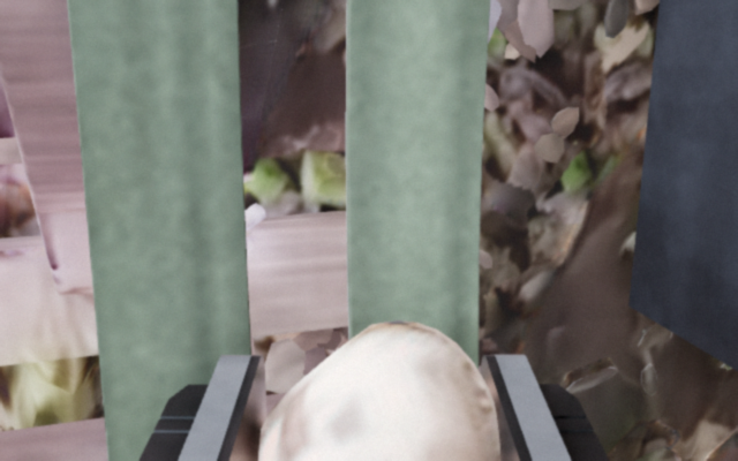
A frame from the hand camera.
Q1. Which of these is closer to the viewer: pixel (700, 99) or pixel (196, 339)?
A1. Pixel (196, 339).

Q2. Compute the norm of the vector from pixel (715, 271) to pixel (700, 99). Answer in cm.
A2. Approximately 6.4 centimeters.

Q3. Given pixel (309, 119) and pixel (460, 226), return the one farther from the camera.
A3. Pixel (309, 119).

Q4. Let me know the depth of pixel (504, 342). Answer in cm.
A4. Approximately 36.6 centimeters.

Q5. how far apart pixel (200, 450) and pixel (309, 119)
Answer in cm.
A5. Approximately 21.2 centimeters.

